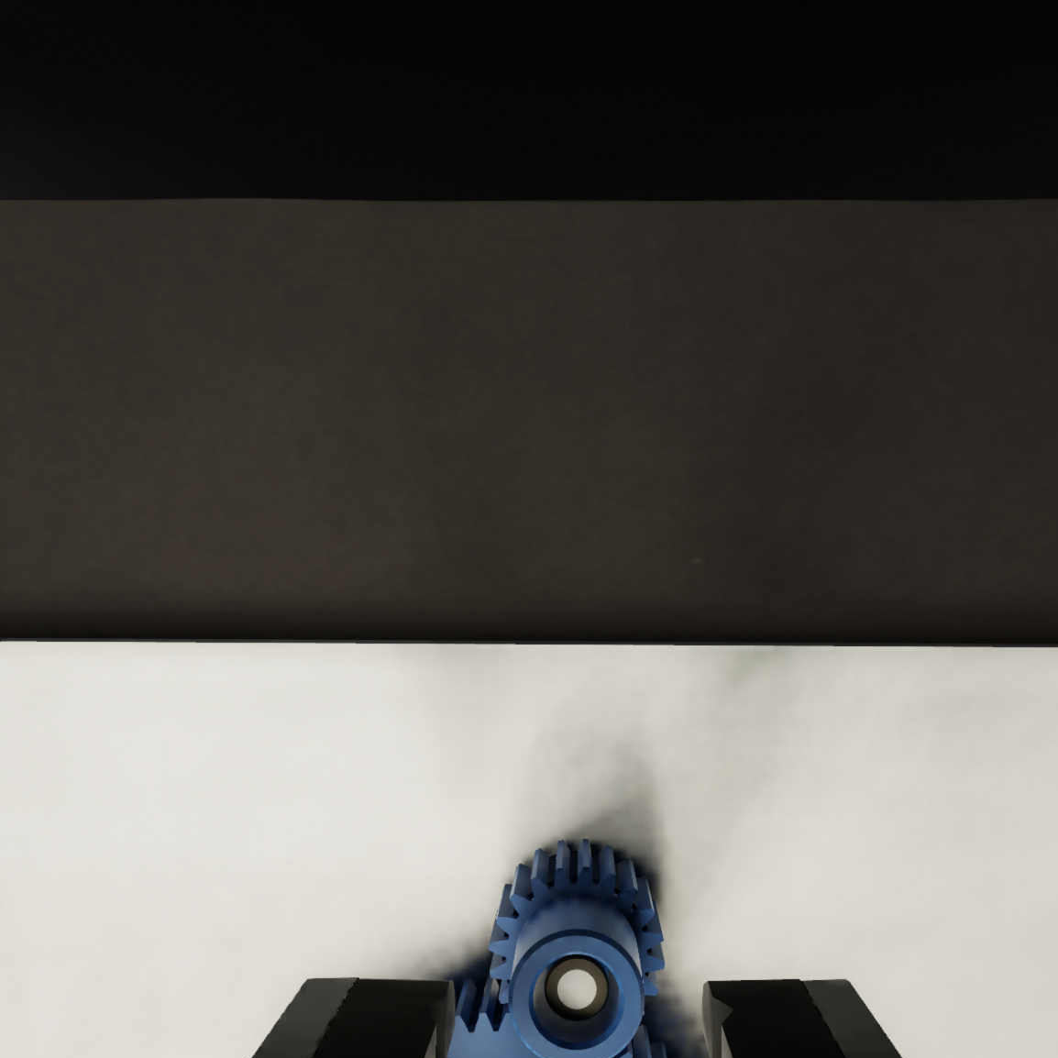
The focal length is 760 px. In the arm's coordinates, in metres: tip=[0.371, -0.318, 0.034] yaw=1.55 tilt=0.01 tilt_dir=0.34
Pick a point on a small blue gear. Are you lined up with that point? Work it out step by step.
Small blue gear: at (627, 928)
Spot straight below the gripper: (578, 995)
Offset right in the picture ≈ 0.006 m
Offset up in the picture ≈ 0.006 m
Picture right, in the arm's axes = (cos(yaw), sin(yaw)) = (cos(1.55), sin(1.55)) = (0.021, 1.000)
Picture up, in the arm's axes = (-sin(yaw), cos(yaw)) = (-1.000, 0.021)
Move = offset right × picture right + offset up × picture up = 0.006 × (0.021, 1.000) + 0.006 × (-1.000, 0.021) = (-0.006, 0.006) m
Goal = tip + move = (0.371, -0.318) + (-0.006, 0.006) = (0.365, -0.312) m
Length of the move = √((-0.006)² + 0.006²) = 0.008 m
Lined up (within 0.02 m)? 0.008 < 0.02, so yes
